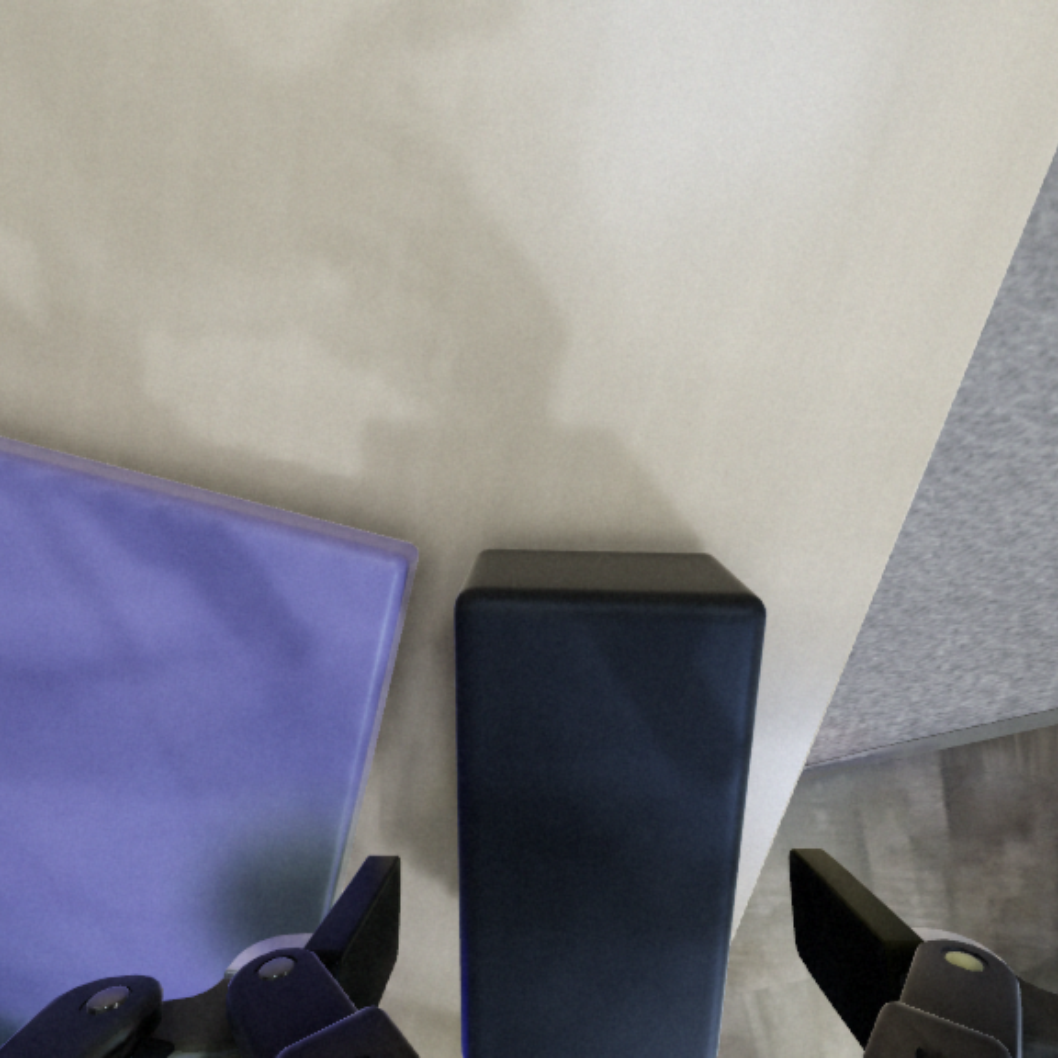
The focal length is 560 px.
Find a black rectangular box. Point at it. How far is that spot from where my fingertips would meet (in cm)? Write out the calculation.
Where the fingertips would meet: at (592, 877), depth ~ 13.5 cm
Black rectangular box: at (562, 652), depth ~ 13.2 cm
Forward = object depth - fingertip depth = 13.2 - 13.5 = -0.3 cm
Right of the fingertips ~ -0.7 cm
Down from the fingertips ~ -5.5 cm
Total distance = sqrt(forward**2 + right**2 + down**2) = sqrt((-0.3)**2 + (-0.7)**2 + (-5.5)**2) = 5.6 cm
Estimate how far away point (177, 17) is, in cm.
14.4
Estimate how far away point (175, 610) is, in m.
0.15
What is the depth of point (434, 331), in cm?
16.1
